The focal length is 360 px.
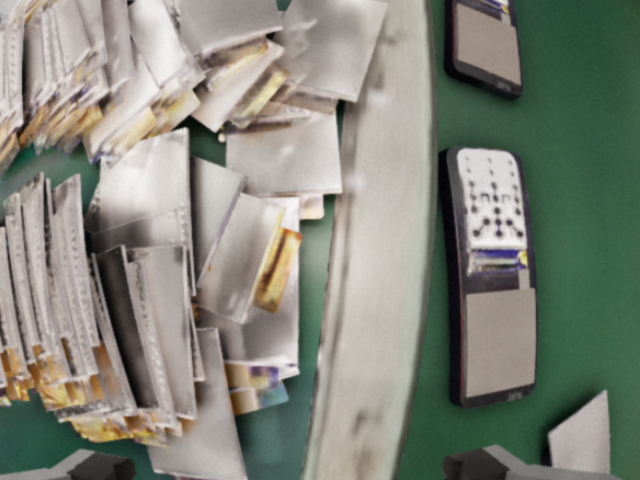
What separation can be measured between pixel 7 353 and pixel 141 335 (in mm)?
74

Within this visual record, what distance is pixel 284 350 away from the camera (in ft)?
0.46

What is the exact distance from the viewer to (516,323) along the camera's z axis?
0.16 meters

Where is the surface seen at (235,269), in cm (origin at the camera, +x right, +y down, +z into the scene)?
(-3.4, 1.2, 14.2)

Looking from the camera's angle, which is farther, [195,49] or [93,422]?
[195,49]

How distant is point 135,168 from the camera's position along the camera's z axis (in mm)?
143

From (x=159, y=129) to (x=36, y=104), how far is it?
0.08 m

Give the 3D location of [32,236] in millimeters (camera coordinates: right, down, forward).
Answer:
(-124, -4, 122)

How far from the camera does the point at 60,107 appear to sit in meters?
0.14

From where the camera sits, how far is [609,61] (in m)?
0.21

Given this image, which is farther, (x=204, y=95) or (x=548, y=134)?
(x=548, y=134)

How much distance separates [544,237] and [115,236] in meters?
0.22

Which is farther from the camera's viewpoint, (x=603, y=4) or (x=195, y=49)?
(x=603, y=4)

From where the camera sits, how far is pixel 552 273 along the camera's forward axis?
177mm

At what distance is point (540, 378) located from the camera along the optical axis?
168 mm

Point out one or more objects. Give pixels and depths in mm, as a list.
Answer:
- phone assembly (478, 311): 158 mm

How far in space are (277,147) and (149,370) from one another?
0.11 metres

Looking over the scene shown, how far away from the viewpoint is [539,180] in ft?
0.60
